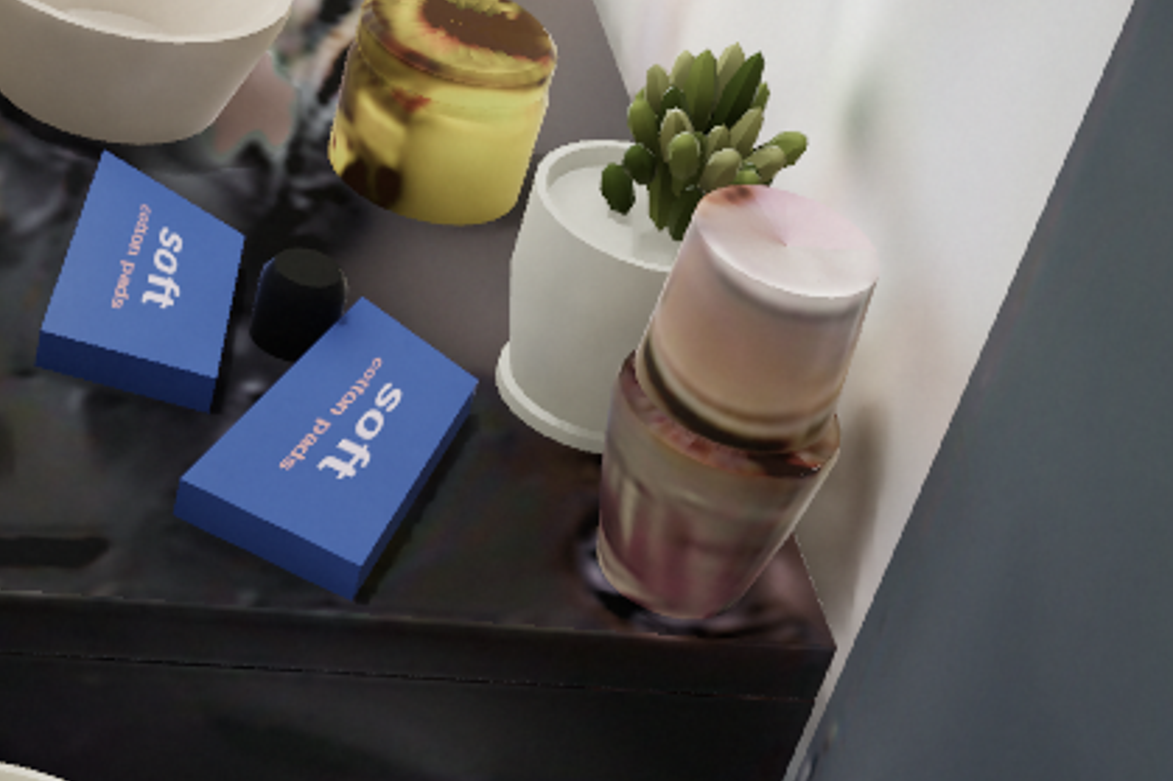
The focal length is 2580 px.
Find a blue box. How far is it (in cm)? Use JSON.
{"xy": [398, 396], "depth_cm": 75.3}
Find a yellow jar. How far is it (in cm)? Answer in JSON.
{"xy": [396, 138], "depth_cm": 83.8}
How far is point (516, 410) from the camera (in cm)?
78.5
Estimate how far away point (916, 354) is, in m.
0.714
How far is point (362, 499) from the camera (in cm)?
71.1
